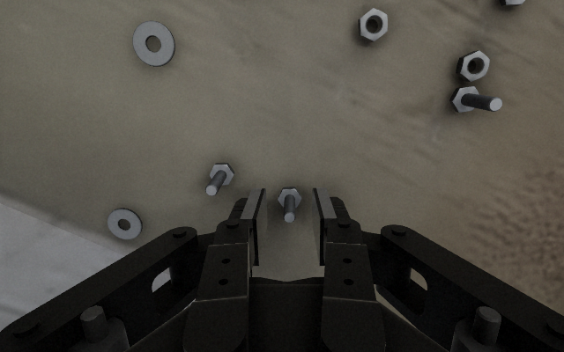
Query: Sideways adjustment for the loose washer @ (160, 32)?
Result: Left: 61 millimeters
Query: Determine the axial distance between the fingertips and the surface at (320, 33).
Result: About 20 millimeters
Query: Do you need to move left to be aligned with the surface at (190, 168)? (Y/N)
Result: Y
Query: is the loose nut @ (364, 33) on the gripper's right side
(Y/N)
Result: Y
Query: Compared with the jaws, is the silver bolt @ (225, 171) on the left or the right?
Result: Left
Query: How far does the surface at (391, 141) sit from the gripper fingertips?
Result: About 65 millimeters
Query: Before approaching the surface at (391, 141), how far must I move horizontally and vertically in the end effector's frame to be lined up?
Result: Right: 53 millimeters, then up: 31 millimeters
